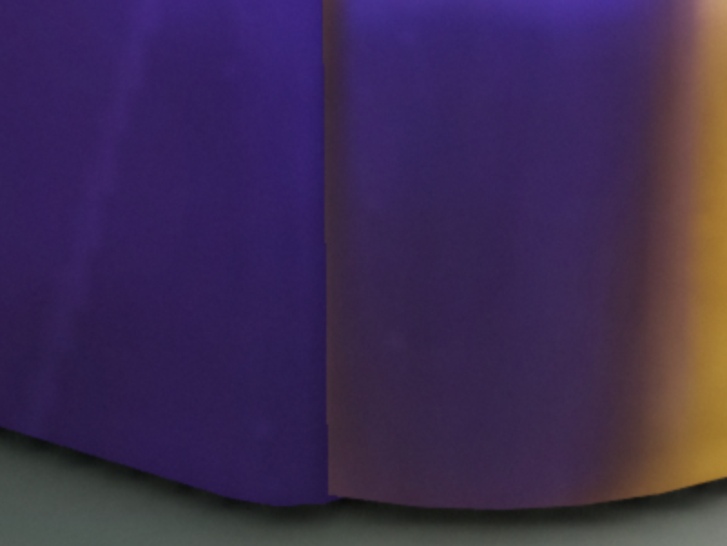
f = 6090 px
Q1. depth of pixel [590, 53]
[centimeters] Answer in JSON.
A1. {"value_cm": 55.5}

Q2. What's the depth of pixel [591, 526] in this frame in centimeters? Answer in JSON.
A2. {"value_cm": 58.6}

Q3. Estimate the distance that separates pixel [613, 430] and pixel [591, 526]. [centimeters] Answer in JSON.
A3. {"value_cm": 1.2}

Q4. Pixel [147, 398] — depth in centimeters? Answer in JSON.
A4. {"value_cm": 58.4}

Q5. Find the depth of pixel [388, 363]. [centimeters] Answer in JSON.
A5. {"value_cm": 57.4}

